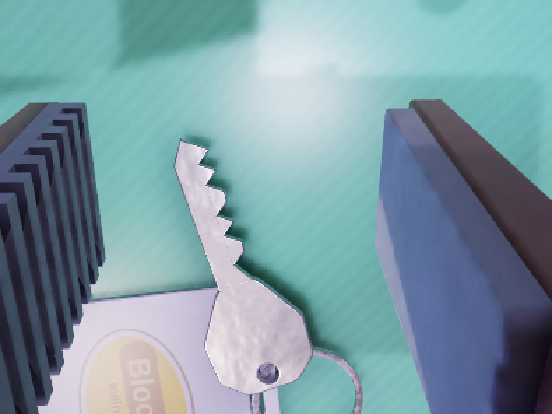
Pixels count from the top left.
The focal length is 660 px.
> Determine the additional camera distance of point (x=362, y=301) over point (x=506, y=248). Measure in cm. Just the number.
10.8
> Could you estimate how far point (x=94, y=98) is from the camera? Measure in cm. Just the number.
14.1
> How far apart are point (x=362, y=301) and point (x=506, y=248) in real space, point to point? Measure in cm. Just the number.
11.0
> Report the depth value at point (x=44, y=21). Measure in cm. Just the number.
13.7
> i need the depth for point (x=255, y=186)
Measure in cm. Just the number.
14.6
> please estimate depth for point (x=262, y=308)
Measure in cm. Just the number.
14.7
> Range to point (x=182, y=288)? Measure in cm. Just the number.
15.0
